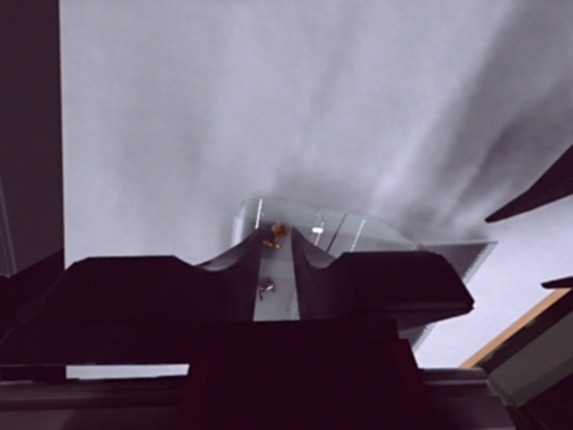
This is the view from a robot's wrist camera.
Question: From this vantage point, how far off is the bronze cufflink at <277, 229>? Roughly is fine.
Answer: 15 cm

Question: Could you tell me how far apart the bronze cufflink at <277, 229> and the spot at pixel <174, 236> really are? Roughly is fine.
Answer: 9 cm

Question: I want the depth gap: how far behind the spot at pixel <338, 140> is the spot at pixel <562, 270>? Roughly is fine.
Answer: 7 cm

Question: I wonder if the spot at pixel <309, 29> is further away from the camera than the spot at pixel <134, 217>. Yes or no?
Answer: No

Question: The spot at pixel <174, 236> closer than 9 cm to the lens? Yes or no?
Answer: No

Question: Depth check: is the spot at pixel <546, 187> in front of the spot at pixel <69, 272> from the camera's point of view? Yes or no?
Answer: No

